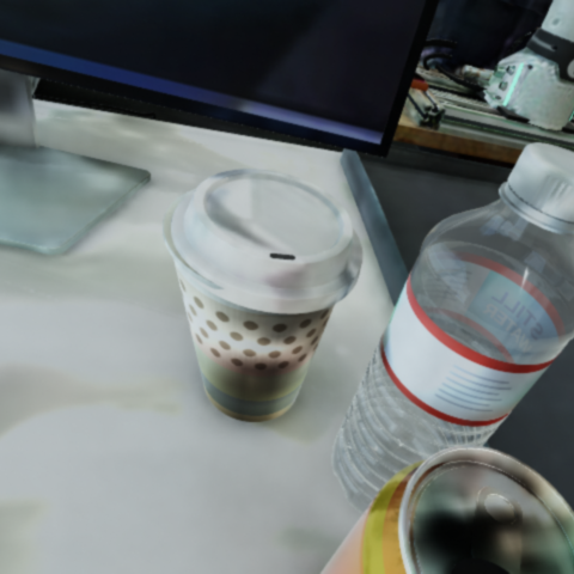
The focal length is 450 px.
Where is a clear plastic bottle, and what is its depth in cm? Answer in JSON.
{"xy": [530, 282], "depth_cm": 13.7}
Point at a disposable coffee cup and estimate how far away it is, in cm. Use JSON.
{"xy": [243, 385], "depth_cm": 22.6}
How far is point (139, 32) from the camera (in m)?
0.268
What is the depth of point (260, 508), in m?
0.223
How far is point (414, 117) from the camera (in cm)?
79.5
